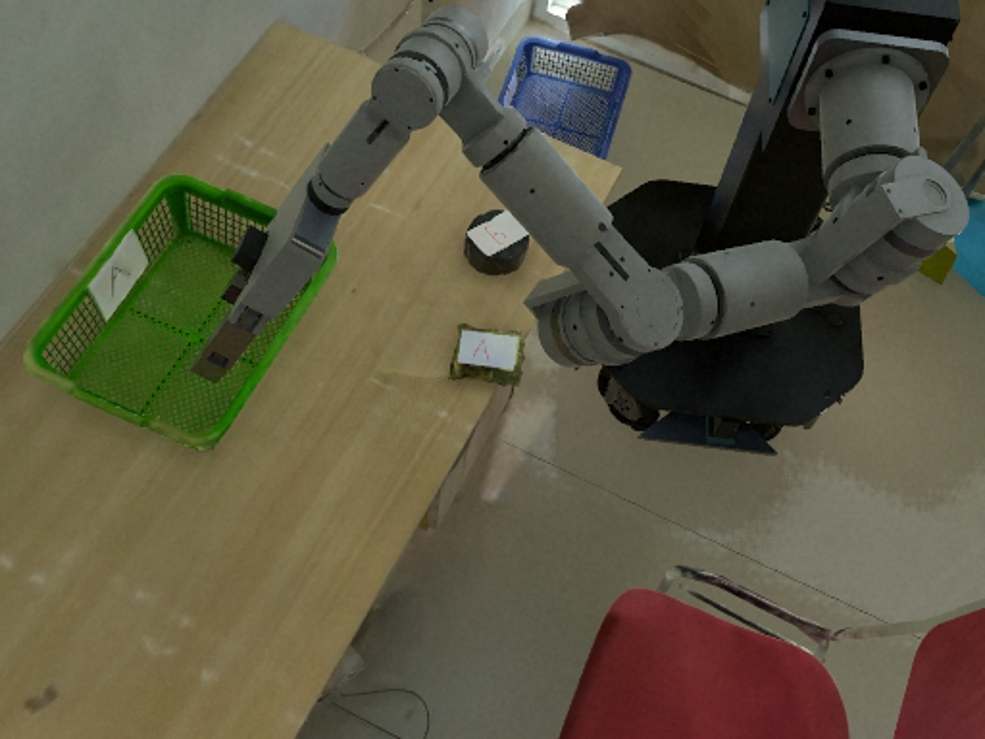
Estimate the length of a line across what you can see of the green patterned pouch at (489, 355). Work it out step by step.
Actual size ≈ 9.4 cm
Edges: (454, 351), (525, 359)
Size in pixels = √((525 - 454)² + (359 - 351)²) = 71 px
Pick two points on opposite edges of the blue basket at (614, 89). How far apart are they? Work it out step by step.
Actual size ≈ 27.6 cm
Edges: (506, 73), (621, 112)
Size in pixels = √((621 - 506)² + (112 - 73)²) = 121 px
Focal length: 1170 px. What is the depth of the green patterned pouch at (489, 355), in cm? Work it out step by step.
Depth = focal length · actual size / size in pixels = 1170 · 9.4 / 71 = 154.9 cm
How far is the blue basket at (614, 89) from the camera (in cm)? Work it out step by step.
Depth = focal length · actual size / size in pixels = 1170 · 27.6 / 121 = 266.9 cm
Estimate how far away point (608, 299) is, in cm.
114.7
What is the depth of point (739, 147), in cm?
187.6
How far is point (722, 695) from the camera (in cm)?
164.5
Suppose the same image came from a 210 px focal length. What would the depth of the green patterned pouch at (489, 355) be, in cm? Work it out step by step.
Depth = focal length · actual size / size in pixels = 210 · 9.4 / 71 = 27.8 cm
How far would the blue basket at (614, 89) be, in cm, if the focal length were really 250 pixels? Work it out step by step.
Depth = focal length · actual size / size in pixels = 250 · 27.6 / 121 = 57.0 cm
